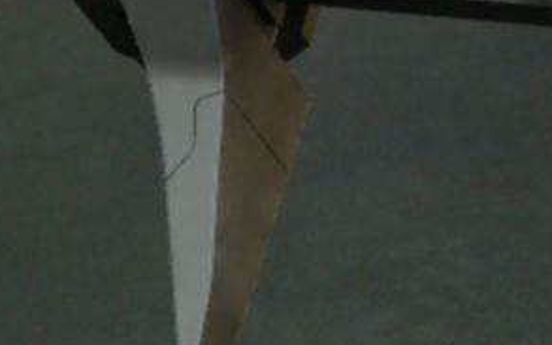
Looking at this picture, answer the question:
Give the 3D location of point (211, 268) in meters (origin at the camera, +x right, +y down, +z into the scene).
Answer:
(-0.012, 0.018, 0.675)

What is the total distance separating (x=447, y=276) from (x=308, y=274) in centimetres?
3.7

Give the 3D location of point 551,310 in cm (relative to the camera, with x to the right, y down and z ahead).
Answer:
(6.9, 3.5, 92.7)

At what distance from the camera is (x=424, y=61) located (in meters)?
1.039

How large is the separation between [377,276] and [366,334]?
0.026 meters

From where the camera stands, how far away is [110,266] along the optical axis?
3.188 feet

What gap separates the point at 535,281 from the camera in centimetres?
93.8

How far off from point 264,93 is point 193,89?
0.022 m

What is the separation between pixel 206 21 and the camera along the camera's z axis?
680 mm

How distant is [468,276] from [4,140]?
0.158m

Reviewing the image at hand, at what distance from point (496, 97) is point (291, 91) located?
1.006 ft

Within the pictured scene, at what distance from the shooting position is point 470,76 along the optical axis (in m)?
1.029

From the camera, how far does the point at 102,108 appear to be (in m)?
1.042

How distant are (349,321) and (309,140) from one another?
90mm

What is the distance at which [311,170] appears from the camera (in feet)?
3.275

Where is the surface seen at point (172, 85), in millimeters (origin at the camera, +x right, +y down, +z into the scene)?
(-19, -16, 686)

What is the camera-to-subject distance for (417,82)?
1030mm

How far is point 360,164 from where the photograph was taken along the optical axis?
99.7 centimetres
